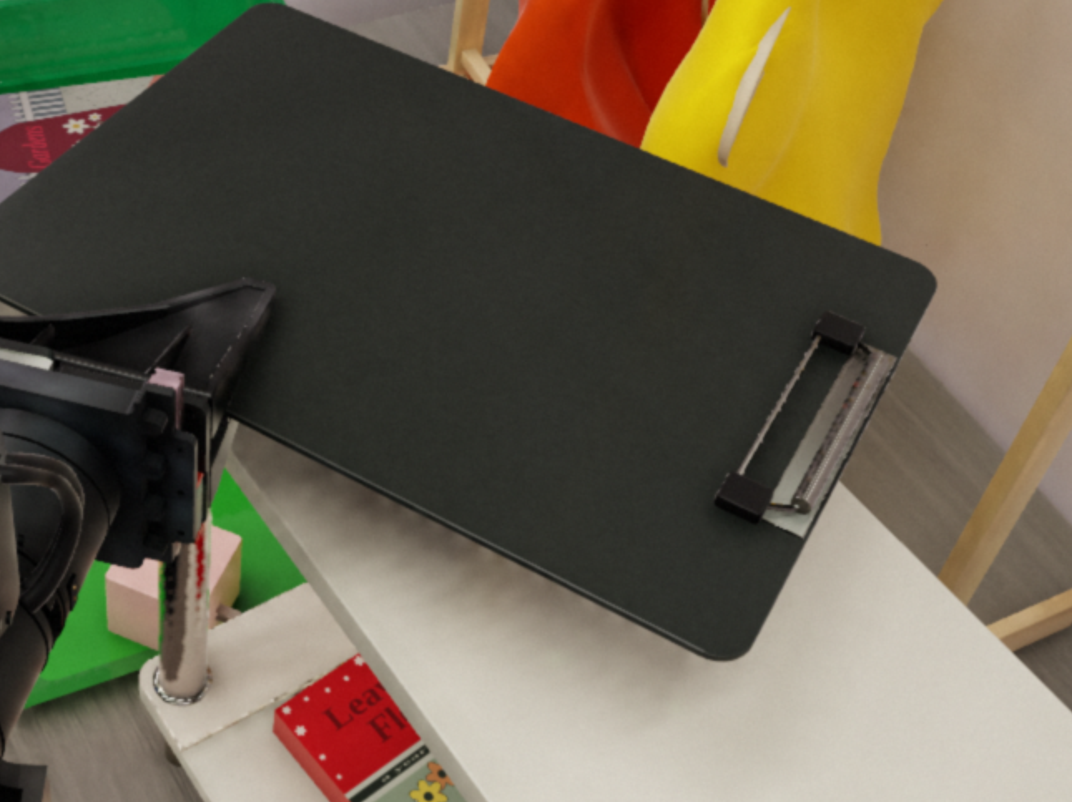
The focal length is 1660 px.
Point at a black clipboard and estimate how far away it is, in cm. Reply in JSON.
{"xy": [667, 462], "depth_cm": 54.9}
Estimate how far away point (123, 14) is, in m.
1.324
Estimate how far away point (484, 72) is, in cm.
131.1
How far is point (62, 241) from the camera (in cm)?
60.3
